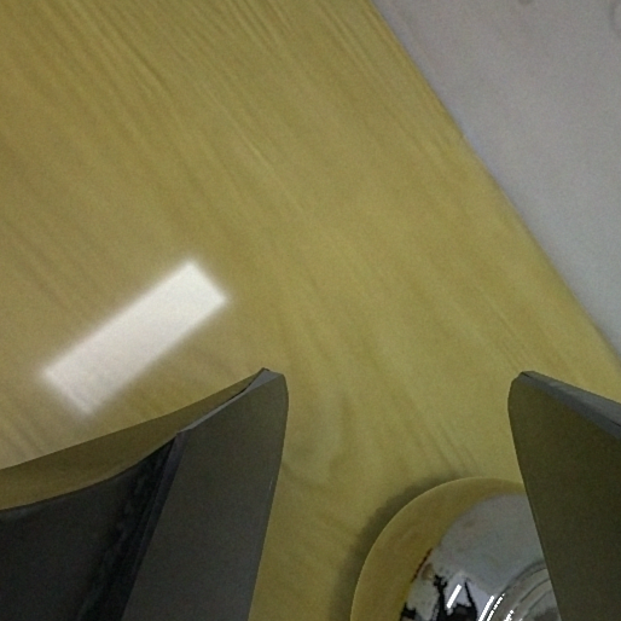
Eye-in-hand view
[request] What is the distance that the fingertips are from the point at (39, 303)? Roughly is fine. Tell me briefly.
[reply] Roughly 18 centimetres.
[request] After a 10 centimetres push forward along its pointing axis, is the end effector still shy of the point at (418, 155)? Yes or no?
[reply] Yes
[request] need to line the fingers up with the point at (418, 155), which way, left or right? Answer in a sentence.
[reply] It's right for the point at (418, 155).
